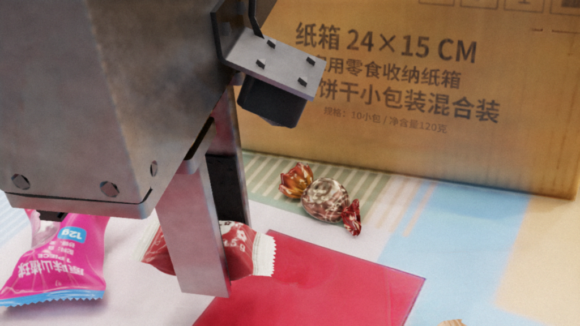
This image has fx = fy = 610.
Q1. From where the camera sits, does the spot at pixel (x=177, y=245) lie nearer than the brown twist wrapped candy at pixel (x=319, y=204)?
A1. Yes

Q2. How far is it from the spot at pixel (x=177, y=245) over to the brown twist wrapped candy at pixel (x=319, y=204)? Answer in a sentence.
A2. From the spot at pixel (x=177, y=245) to the brown twist wrapped candy at pixel (x=319, y=204) it is 0.124 meters.

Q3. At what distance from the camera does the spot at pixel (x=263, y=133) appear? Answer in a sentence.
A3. The camera depth at the spot at pixel (x=263, y=133) is 0.414 meters.

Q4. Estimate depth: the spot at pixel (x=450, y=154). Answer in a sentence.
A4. Along the camera's viewing axis, the spot at pixel (x=450, y=154) is 0.369 meters out.

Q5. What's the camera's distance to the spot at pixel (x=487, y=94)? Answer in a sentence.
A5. The spot at pixel (x=487, y=94) lies at roughly 0.334 meters from the camera.

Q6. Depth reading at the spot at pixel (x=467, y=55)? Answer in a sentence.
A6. The range from the camera to the spot at pixel (x=467, y=55) is 0.324 meters.

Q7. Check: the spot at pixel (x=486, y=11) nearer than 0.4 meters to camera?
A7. Yes

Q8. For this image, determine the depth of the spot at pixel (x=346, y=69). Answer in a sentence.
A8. The distance from the camera to the spot at pixel (x=346, y=69) is 0.357 meters.

